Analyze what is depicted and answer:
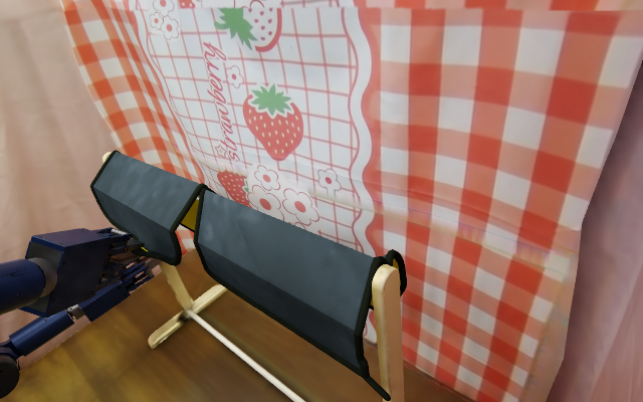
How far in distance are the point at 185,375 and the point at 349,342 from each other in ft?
1.902

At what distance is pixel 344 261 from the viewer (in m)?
0.363

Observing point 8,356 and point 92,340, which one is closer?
point 8,356

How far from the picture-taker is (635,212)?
38.0 centimetres

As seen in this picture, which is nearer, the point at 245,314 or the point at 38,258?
the point at 38,258

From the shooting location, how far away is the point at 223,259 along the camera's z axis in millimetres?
485

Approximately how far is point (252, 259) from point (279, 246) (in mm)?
49

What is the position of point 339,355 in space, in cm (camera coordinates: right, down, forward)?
(1.9, 16.9, 40.7)

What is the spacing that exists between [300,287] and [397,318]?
10.4 centimetres

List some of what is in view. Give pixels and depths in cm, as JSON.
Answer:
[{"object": "dark grey cloth", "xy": [157, 214], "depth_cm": 53.7}]

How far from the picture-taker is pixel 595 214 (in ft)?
1.329

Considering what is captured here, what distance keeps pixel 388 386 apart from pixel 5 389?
0.602m

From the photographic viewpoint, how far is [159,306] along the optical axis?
982mm

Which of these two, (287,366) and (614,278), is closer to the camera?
(614,278)

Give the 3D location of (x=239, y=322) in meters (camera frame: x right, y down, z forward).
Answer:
(-0.197, 0.292, 0.898)

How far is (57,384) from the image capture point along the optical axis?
32.59 inches

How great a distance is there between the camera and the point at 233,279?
501 mm

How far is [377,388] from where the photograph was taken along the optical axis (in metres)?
0.384
